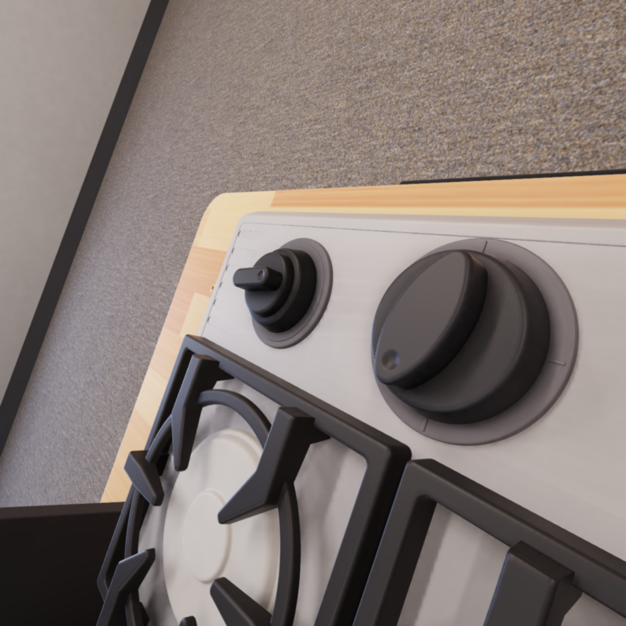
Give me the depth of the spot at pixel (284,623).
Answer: 115 mm
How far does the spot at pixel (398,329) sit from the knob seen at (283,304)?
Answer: 63 mm
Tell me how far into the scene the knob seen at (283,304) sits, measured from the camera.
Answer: 157 mm
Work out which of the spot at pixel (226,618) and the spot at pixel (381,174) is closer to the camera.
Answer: The spot at pixel (226,618)
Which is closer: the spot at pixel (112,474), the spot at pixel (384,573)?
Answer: The spot at pixel (384,573)
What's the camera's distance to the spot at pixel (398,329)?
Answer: 104 mm
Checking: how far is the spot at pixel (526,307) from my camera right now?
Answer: 94 mm
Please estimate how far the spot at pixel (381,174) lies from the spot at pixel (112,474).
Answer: 823 mm
